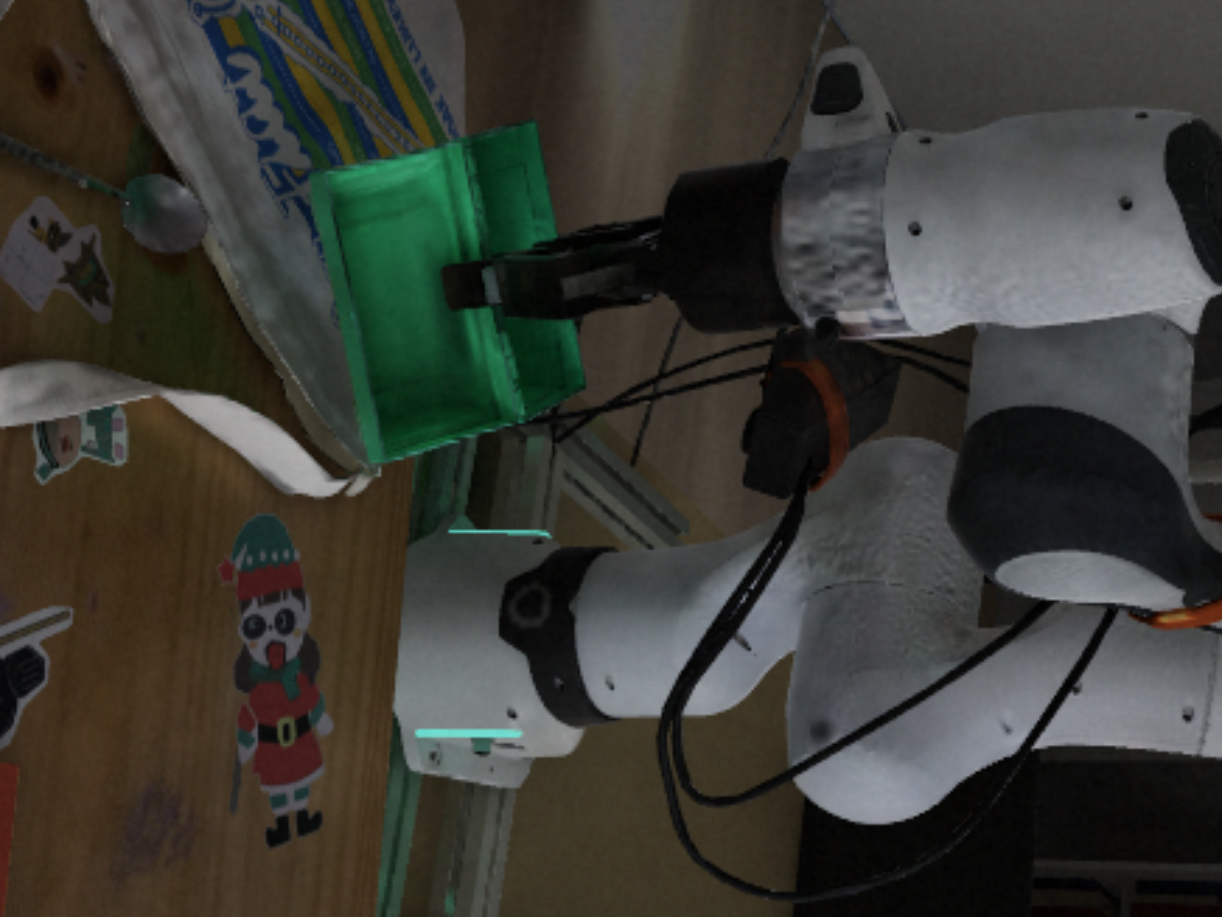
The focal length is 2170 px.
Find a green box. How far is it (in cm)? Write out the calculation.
Location: (376, 203)
Edge pixels: (420, 148), (481, 434)
Size in the image = sqrt((481 - 420)^2 + (434 - 148)^2) = 292 px
Real size ≈ 13.9 cm
Depth = focal length * real size / size in the image = 2170 * 13.9 / 292 = 103.3 cm
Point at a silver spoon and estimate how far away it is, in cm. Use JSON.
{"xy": [152, 214], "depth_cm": 99.5}
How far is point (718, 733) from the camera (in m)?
2.039
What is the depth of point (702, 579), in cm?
137.2
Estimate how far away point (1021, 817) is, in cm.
203.5
